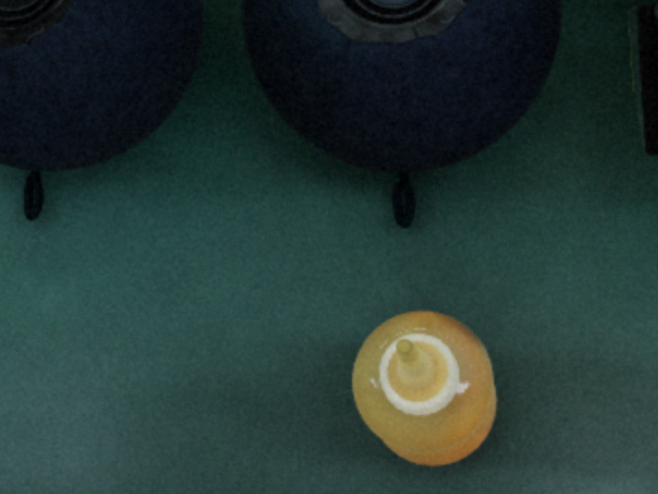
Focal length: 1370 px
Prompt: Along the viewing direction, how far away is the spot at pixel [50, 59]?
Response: Around 52.3 cm.

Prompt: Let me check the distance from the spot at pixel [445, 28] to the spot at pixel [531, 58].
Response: Looks like 4.2 cm.

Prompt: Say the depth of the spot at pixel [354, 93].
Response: Looks like 51.4 cm.

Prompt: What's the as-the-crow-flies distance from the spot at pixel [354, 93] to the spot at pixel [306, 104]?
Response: About 2.4 cm.

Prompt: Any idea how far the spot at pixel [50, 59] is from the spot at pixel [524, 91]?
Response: Just about 18.2 cm.

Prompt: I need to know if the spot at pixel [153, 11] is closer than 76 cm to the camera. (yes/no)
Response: Yes.

